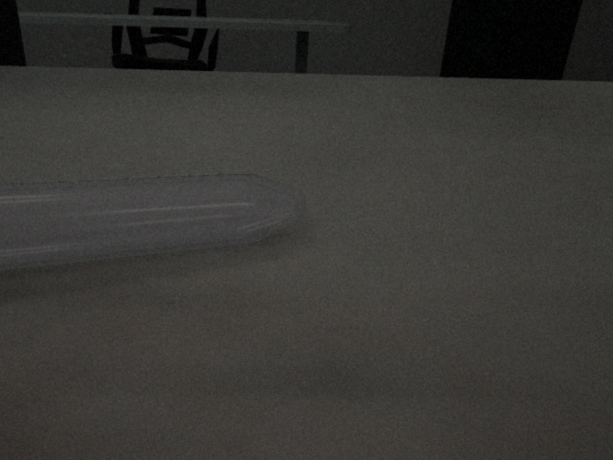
Comparing how far the point at x=321, y=25 and the point at x=13, y=30 are from the camera, the nearer is the point at x=13, y=30.
Relative to the camera, the point at x=2, y=46 sits at a depth of 51cm.
The distance between the camera and the point at x=240, y=26 comes out to 181cm.
Between the point at x=239, y=24 and the point at x=208, y=23, the distance is 11cm.
The distance from the camera to the point at x=217, y=26 is 180cm.
The real-world distance between the point at x=321, y=25 and the point at x=217, y=26 is approximately 38cm.
The 3D distance between the point at x=2, y=46 and the point at x=240, y=26 comes to 141cm.
